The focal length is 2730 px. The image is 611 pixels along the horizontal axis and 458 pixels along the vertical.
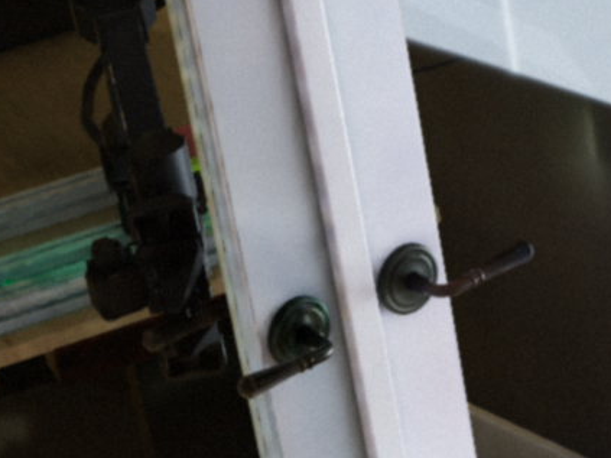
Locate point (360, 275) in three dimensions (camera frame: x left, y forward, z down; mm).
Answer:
(-49, 2451, 42)

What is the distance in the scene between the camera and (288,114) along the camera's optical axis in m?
2.367

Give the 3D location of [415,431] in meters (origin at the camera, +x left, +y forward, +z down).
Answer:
(-0.103, 2.559, 0.190)

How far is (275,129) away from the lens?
2.362 metres

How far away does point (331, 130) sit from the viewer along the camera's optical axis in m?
2.386

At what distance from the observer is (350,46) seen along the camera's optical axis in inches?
94.03

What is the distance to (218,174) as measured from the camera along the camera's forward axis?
7.680 ft

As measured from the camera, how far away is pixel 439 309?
2.537m

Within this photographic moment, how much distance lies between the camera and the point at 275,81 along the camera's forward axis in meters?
2.348

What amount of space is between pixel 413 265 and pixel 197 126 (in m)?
0.280

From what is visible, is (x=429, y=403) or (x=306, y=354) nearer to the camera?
(x=306, y=354)

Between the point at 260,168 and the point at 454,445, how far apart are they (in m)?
0.392

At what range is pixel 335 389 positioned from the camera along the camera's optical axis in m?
2.486

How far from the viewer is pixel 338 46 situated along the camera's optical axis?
7.810 feet

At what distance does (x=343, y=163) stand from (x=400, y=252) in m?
0.121

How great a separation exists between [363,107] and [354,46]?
5.8 cm

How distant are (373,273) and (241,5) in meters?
0.309

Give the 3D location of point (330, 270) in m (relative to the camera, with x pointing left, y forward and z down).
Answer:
(-0.022, 2.444, 0.038)

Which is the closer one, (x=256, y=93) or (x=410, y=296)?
(x=256, y=93)

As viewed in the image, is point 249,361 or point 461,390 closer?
point 249,361

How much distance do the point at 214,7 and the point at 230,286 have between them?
0.852 ft
